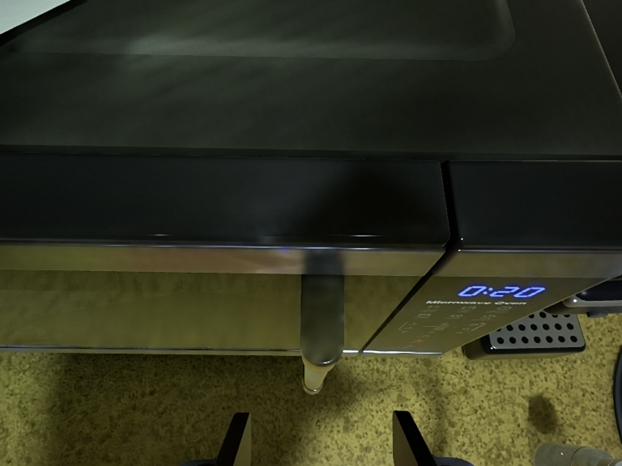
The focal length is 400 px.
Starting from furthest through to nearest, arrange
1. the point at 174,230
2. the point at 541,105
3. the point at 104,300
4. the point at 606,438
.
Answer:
the point at 606,438
the point at 104,300
the point at 541,105
the point at 174,230

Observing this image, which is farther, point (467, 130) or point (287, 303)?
point (287, 303)

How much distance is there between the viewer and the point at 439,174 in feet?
0.464

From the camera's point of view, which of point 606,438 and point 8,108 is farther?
point 606,438

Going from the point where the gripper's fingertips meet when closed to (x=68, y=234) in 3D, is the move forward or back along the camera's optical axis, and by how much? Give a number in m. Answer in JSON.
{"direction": "back", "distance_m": 0.026}

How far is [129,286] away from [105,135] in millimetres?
71

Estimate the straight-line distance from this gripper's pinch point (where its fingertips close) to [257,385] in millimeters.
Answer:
246

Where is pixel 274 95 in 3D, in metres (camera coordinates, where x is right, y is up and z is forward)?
(-0.014, 0.053, 0.153)

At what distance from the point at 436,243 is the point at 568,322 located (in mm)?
307

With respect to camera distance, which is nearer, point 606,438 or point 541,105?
point 541,105

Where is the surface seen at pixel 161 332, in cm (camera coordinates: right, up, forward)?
(-10.6, -7.0, 28.0)

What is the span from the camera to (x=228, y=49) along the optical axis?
16.2 centimetres

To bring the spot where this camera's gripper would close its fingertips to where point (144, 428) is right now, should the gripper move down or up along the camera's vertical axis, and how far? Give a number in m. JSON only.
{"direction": "down", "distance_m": 0.103}

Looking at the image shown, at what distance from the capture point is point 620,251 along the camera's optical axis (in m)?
0.134

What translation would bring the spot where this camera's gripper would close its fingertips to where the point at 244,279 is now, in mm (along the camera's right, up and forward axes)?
(-32, 59, 12)

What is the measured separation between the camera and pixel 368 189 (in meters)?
0.138

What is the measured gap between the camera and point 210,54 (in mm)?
162

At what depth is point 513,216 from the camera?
0.134 meters

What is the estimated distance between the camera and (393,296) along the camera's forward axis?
0.190 metres

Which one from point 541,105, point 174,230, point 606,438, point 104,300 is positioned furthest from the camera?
point 606,438

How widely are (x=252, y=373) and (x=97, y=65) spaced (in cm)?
31.1

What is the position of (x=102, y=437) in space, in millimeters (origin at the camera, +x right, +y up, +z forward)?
(-192, -189, 365)

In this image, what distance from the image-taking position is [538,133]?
147 millimetres

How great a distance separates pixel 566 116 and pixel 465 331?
157mm

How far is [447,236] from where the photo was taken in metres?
0.132

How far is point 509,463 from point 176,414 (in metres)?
0.311

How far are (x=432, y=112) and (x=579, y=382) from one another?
379 mm
